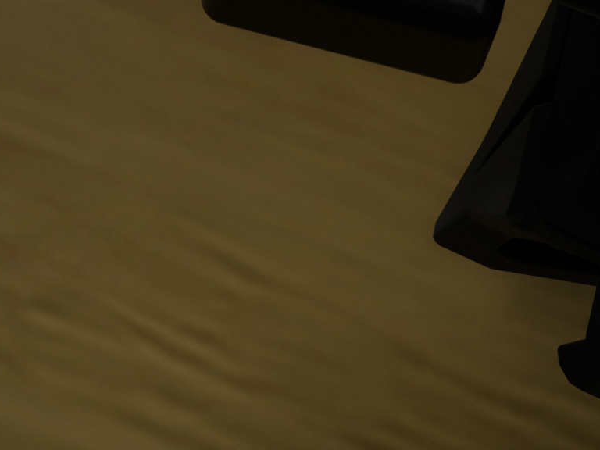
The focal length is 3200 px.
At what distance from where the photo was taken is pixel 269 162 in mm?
636

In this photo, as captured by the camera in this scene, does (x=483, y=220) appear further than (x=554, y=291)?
No

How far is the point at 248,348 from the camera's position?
622 millimetres

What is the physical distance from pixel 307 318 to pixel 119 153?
0.169ft

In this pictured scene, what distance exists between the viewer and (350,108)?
0.640m

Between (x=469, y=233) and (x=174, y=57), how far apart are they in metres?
0.109

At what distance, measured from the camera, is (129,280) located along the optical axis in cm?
62.9

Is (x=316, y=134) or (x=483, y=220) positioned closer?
(x=483, y=220)

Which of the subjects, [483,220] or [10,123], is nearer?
[483,220]

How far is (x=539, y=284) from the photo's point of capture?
2.048ft

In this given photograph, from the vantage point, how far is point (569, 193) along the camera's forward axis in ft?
1.611

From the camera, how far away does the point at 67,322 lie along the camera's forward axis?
2.054 ft

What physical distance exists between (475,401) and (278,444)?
0.127 ft

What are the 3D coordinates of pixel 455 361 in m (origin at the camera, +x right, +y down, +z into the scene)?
(0.030, 0.026, 0.619)

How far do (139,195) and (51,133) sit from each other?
2.3 cm

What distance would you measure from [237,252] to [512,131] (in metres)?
0.120

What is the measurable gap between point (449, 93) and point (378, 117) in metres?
0.015

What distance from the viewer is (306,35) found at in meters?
0.456

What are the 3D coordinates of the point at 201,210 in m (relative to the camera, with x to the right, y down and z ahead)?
(-0.020, -0.003, 0.633)

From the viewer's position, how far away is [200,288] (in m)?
0.627

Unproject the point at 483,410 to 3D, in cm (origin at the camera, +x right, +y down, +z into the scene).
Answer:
(3.5, 3.6, 61.6)
